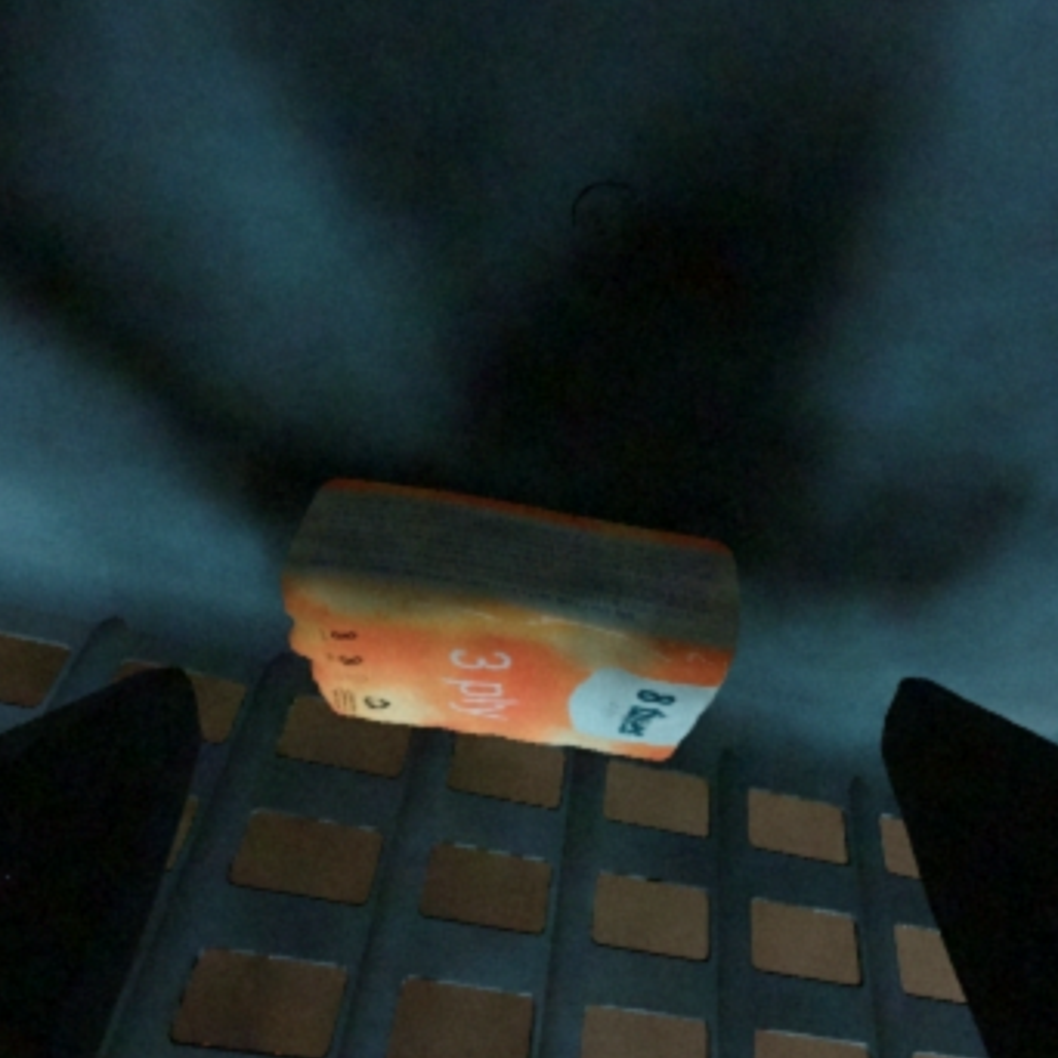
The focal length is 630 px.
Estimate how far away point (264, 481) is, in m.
0.114
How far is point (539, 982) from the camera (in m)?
0.123
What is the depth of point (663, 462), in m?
0.098
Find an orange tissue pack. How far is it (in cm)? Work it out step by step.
Location: (629, 651)
Edge pixels: (282, 587), (736, 652)
Size in pixels = sqrt((736 - 282)^2 + (652 - 587)^2) = 459 px
Actual size: about 6.8 cm
Depth = focal length * actual size / size in pixels = 630 * 6.8 / 459 = 9.3 cm
